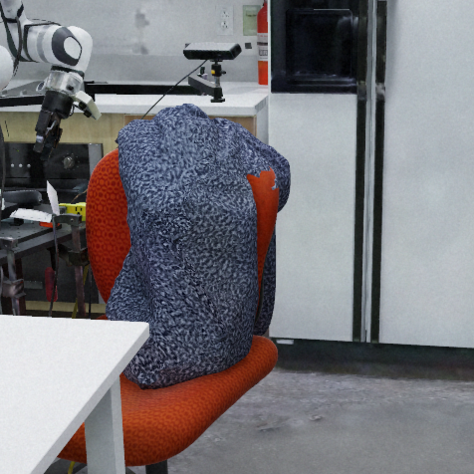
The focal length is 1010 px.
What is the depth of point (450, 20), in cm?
300.6
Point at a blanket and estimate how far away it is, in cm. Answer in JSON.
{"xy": [197, 317], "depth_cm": 213.3}
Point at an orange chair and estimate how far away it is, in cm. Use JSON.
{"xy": [147, 430], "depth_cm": 198.0}
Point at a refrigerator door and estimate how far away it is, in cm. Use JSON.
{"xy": [423, 216], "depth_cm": 319.8}
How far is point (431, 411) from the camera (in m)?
3.158
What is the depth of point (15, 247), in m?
2.188
